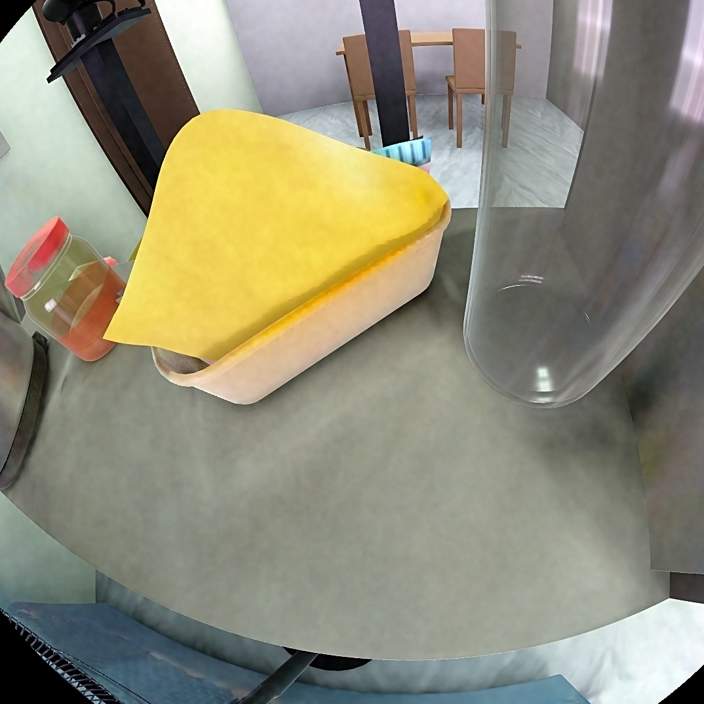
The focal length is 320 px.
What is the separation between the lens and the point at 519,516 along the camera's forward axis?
0.147 metres

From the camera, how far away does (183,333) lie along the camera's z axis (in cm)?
13.7

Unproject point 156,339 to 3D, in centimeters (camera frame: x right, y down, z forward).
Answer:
(-9.0, -0.4, 13.2)

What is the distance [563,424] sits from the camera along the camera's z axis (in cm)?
16.4

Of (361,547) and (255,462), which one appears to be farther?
(255,462)

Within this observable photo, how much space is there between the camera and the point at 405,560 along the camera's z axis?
0.493 feet

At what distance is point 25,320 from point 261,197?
62.6 centimetres

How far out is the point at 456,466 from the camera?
0.170m

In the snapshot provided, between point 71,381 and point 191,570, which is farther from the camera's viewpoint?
point 71,381

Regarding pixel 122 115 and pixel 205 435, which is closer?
pixel 205 435

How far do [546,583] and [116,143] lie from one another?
2.070 meters

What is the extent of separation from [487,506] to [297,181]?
0.184 m

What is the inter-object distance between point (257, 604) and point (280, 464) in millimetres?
93

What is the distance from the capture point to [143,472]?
0.204m

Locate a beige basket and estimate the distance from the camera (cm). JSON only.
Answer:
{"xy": [270, 366], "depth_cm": 18.2}

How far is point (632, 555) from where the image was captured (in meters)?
0.113

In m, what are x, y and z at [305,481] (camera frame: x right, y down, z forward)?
(-0.028, 0.077, 0.183)

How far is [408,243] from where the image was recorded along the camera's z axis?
16.3 centimetres
